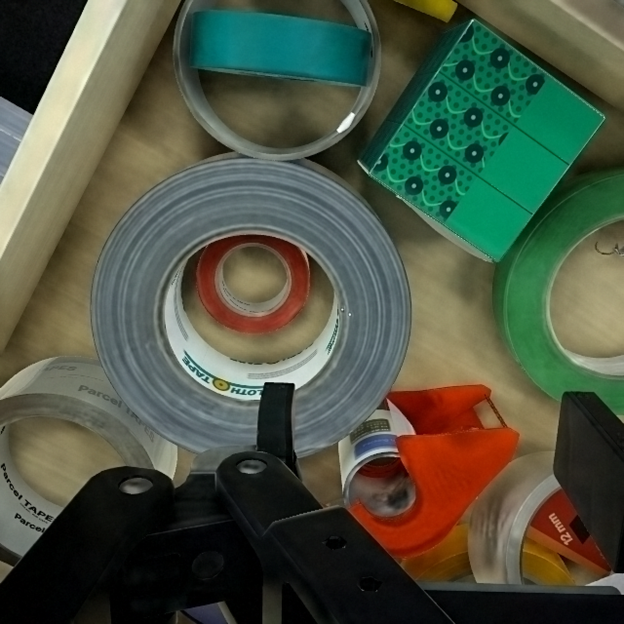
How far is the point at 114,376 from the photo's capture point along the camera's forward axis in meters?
0.323

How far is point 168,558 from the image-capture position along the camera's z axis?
0.382 ft

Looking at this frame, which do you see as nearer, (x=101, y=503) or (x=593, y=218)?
(x=101, y=503)

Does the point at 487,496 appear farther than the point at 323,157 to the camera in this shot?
Yes

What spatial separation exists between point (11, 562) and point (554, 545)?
0.905ft

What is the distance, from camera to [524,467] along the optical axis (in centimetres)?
36.5

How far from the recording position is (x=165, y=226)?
0.305 metres

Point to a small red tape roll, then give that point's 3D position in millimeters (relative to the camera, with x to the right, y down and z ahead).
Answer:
(214,282), at (-46, -14, 342)

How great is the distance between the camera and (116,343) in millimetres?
319

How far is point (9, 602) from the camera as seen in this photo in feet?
0.289

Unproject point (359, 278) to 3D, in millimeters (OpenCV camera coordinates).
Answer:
(20, -14, 313)

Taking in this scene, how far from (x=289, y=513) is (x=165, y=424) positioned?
0.233 metres

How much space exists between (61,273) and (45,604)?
0.292 meters

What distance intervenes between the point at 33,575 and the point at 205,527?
2.9cm

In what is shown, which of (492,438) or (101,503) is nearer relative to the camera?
(101,503)

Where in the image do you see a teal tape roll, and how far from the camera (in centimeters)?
[307,61], 26.7 centimeters

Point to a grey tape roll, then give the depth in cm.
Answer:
(198, 383), 32.5 cm

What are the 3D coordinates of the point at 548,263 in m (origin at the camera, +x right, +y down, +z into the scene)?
(0.109, -0.022, 0.335)

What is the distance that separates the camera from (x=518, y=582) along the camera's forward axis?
12.99 inches

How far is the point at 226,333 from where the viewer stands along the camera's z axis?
0.370 metres
